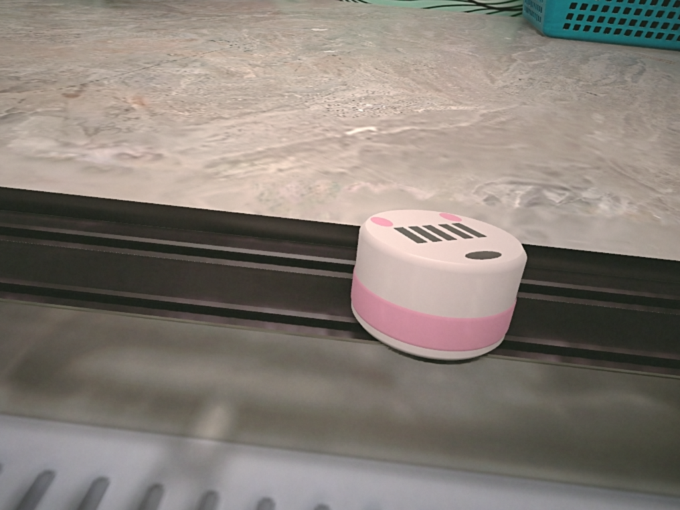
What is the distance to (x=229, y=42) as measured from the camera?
15.94 inches

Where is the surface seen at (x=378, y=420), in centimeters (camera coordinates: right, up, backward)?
(0.9, -3.8, -9.6)

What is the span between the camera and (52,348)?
105 mm

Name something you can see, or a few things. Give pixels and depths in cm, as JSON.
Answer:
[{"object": "teal plastic basket", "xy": [551, 20], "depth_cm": 53.7}]

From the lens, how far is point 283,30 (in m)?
0.472

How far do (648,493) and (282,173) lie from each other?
0.168 meters

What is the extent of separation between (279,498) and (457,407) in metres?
0.046

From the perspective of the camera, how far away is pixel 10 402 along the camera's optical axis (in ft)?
0.304

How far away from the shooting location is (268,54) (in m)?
0.377

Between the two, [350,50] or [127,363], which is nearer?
[127,363]

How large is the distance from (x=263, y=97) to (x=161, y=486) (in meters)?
0.252

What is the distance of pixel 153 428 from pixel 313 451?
35 millimetres

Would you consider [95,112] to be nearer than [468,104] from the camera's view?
Yes

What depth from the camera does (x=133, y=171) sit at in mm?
186

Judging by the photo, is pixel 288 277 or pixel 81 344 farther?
pixel 288 277

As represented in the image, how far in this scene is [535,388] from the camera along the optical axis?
0.346ft

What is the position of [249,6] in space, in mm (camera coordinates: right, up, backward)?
(-133, 365, -601)

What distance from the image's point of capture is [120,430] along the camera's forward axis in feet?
0.293
